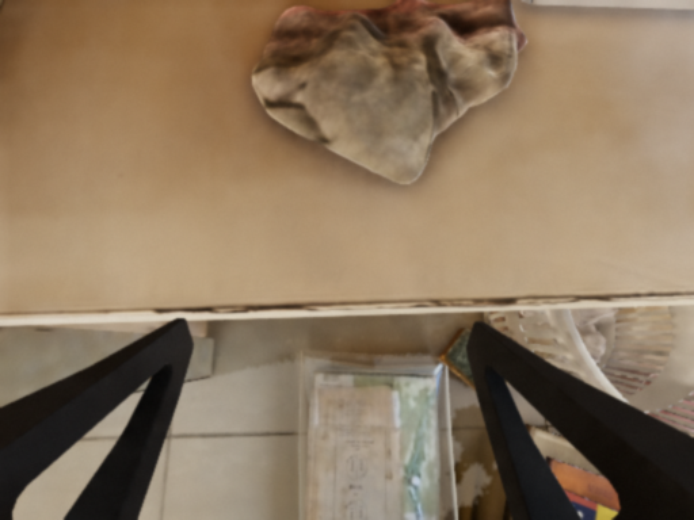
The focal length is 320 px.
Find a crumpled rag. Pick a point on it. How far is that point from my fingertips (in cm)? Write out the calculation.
Where the fingertips would meet: pixel (332, 333), depth: about 11.4 cm
Crumpled rag: pixel (416, 87), depth: about 18.1 cm
Ahead = object depth - fingertip depth = 18.1 - 11.4 = 6.7 cm
Right of the fingertips: about 4.5 cm
Down from the fingertips: about -12.4 cm
Distance = sqrt(ahead^2 + right^2 + down^2) = sqrt(6.7^2 + 4.5^2 + (-12.4)^2) = 14.8 cm
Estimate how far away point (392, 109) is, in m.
0.175
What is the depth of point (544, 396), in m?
0.076
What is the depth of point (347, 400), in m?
0.491
